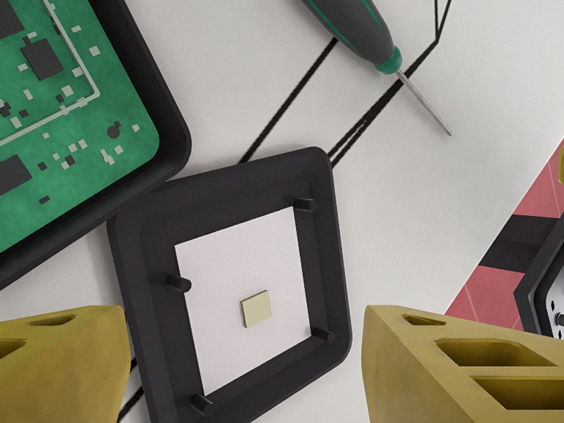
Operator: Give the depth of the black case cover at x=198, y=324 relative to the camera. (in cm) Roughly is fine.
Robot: 20
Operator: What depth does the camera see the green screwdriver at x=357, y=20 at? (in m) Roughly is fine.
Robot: 0.22
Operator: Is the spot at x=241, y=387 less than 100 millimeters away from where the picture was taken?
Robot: no
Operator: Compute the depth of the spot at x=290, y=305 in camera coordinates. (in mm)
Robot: 227
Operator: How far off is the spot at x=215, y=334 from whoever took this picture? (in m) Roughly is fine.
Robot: 0.20
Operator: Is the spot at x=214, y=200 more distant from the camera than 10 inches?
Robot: no
